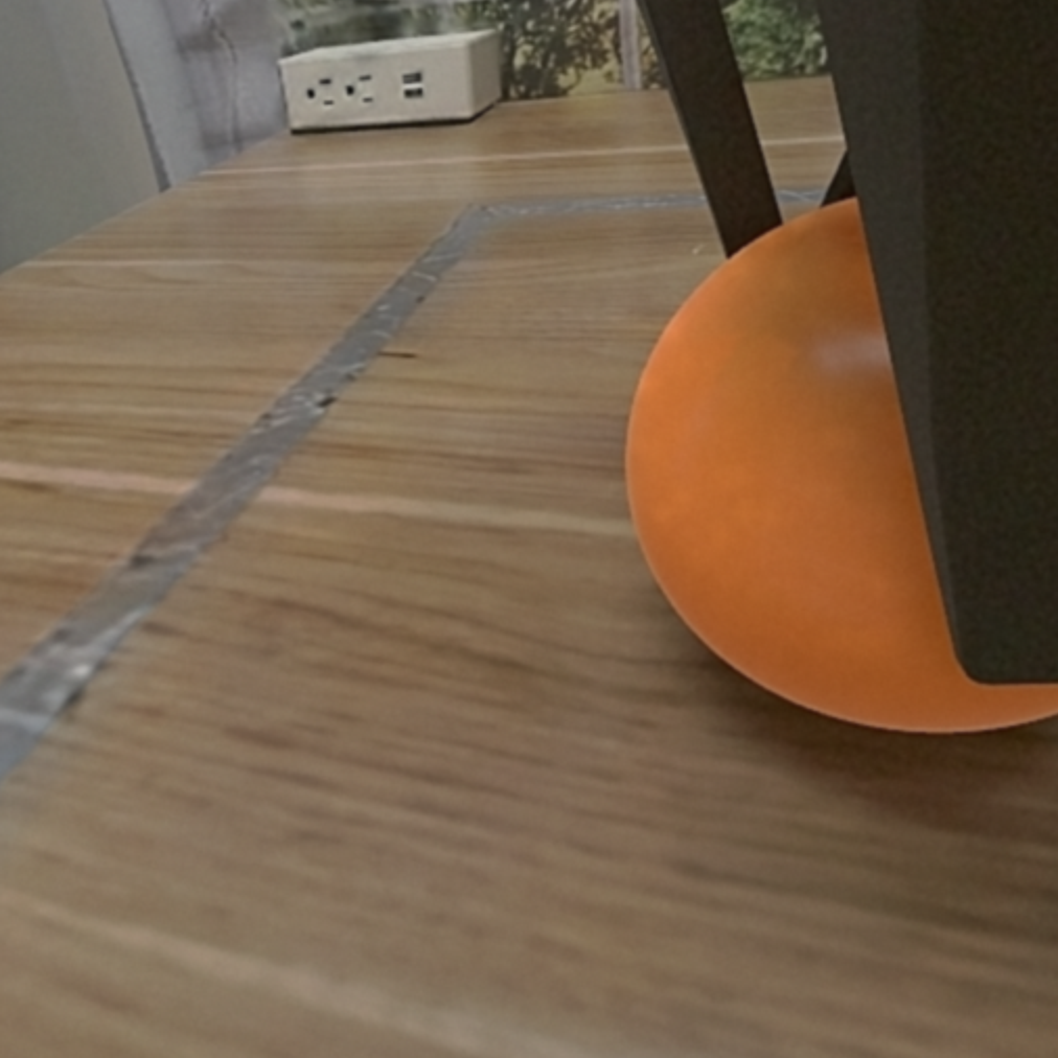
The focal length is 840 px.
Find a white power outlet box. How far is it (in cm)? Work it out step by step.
Location: (389, 101)
Edges: (282, 97), (499, 74)
Apparent size = sqrt((499 - 282)**2 + (97 - 74)**2) = 218 px
Physical size ~ 15.2 cm
Depth = focal length * physical size / apparent size = 840 * 15.2 / 218 = 58.6 cm
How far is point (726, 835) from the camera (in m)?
0.119
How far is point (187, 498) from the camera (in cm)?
21.3
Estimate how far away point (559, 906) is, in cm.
11.4
